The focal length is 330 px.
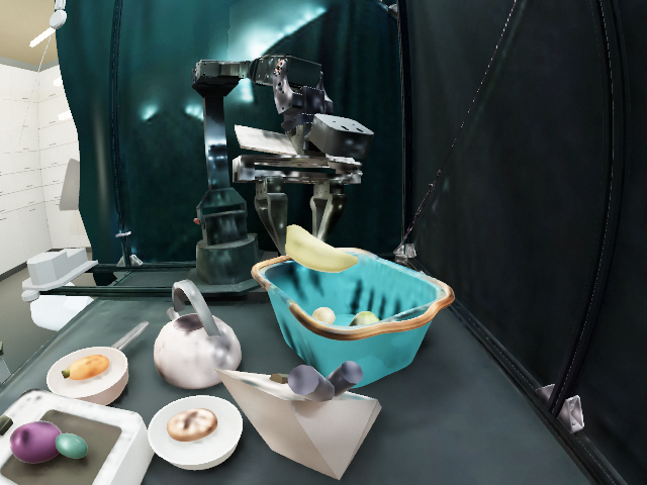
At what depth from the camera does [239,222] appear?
0.668 meters

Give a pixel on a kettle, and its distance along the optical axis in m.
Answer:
[210,341], 0.387 m

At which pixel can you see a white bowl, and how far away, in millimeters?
(218, 448), 280 millimeters

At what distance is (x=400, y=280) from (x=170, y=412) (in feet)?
1.160

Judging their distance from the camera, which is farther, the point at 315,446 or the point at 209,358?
the point at 209,358

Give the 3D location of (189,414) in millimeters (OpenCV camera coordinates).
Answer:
(-140, 180, 295)

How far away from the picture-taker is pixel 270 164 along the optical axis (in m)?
0.376

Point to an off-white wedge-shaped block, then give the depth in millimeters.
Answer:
(294,428), 216 millimeters

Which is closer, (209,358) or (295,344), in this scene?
(209,358)

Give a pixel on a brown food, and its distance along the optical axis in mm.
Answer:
(200, 421), 291 mm

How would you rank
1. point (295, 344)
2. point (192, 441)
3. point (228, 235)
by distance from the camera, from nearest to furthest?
1. point (192, 441)
2. point (295, 344)
3. point (228, 235)

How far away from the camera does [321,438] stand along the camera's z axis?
22.2 centimetres

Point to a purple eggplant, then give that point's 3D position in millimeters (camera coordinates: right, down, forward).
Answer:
(32, 438), at (-247, 166, 170)

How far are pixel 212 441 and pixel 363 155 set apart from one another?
322 millimetres

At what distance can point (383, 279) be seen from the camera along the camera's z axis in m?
0.510

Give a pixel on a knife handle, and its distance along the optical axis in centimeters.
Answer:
(352, 371), 22.7 centimeters

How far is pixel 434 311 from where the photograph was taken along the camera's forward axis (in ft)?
1.134

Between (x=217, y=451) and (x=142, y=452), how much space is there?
0.077m

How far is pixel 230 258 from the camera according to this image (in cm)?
62.4

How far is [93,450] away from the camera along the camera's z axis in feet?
0.688

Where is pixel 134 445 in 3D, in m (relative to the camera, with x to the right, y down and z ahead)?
(-0.173, 0.186, 0.232)

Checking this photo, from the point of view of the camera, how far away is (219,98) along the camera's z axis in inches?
24.57

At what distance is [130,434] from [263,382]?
6.12 inches
